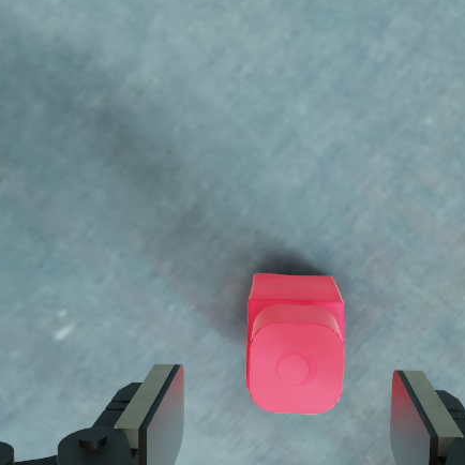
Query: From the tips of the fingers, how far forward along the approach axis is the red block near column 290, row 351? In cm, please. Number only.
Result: 2.7
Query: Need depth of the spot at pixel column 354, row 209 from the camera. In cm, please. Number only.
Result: 22.4
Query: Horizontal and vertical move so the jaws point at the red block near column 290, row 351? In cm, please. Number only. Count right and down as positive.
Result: +0.1, -0.5
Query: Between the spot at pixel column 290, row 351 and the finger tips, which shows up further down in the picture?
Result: the finger tips
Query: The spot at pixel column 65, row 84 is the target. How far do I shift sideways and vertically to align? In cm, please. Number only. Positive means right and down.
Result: -8.5, -9.0
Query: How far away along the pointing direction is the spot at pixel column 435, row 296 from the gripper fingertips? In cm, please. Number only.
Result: 8.3
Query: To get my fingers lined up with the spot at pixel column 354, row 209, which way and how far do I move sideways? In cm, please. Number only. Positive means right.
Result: +2.6
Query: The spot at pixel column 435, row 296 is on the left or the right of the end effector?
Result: right
